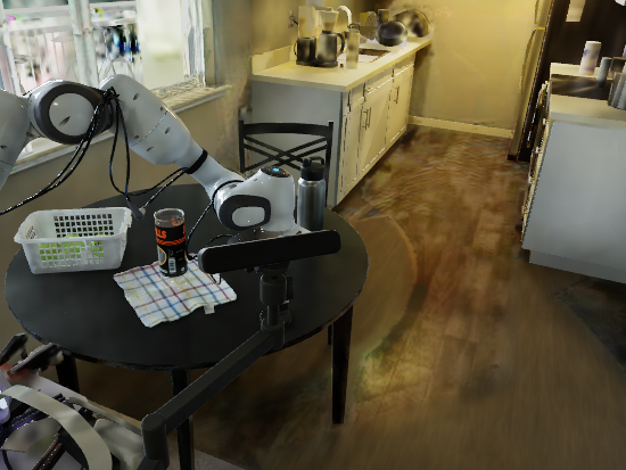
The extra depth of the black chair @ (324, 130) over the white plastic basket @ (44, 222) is 0.9 meters.
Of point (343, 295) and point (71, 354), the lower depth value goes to point (71, 354).
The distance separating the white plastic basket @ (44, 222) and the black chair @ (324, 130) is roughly 1.3 meters.
